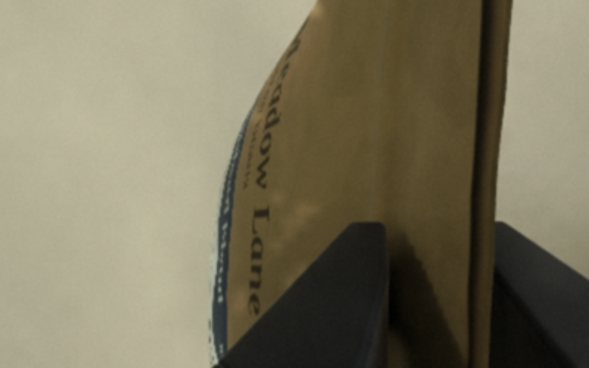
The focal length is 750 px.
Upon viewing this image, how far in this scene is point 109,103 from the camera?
30.2 cm

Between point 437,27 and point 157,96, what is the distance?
23.7cm

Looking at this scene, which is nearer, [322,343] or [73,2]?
[322,343]

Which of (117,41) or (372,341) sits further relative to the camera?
(117,41)

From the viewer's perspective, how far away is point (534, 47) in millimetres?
353

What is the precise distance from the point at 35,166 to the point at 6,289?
46 mm

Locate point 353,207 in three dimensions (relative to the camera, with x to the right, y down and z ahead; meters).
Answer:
(0.008, 0.003, 0.104)

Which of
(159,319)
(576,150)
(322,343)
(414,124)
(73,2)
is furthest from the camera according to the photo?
(576,150)

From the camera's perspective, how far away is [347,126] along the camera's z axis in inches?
4.31

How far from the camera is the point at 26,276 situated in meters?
0.280

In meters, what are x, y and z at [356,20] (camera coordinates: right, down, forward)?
(0.009, -0.025, 0.113)

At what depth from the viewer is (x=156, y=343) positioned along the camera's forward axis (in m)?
0.284

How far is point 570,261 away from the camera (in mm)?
330

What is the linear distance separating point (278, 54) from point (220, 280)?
169 mm

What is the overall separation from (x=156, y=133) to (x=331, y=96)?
0.638 ft

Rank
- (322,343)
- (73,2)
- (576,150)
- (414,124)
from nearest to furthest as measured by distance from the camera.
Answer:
(322,343)
(414,124)
(73,2)
(576,150)

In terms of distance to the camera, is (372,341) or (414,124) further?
(414,124)

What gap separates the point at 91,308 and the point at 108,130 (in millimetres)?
68

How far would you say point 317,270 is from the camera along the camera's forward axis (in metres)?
0.071

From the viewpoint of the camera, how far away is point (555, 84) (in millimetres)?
350

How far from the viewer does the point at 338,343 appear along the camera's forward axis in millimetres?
57

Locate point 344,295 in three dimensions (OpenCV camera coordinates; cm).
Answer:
(0.4, 1.0, 6.5)
